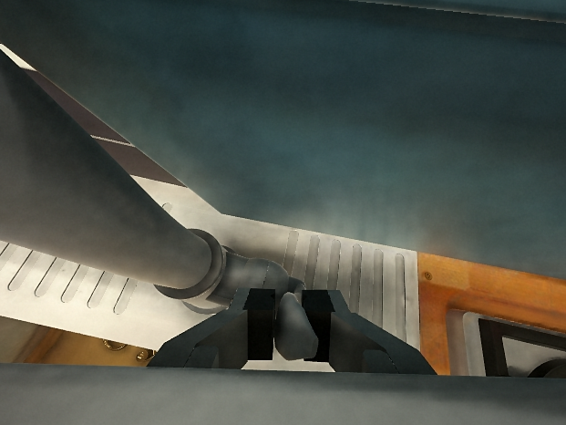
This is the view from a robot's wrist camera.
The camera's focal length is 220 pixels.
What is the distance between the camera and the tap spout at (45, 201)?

3.1 cm.

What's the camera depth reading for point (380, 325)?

16.7 cm.

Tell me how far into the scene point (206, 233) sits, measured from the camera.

10.9 cm.

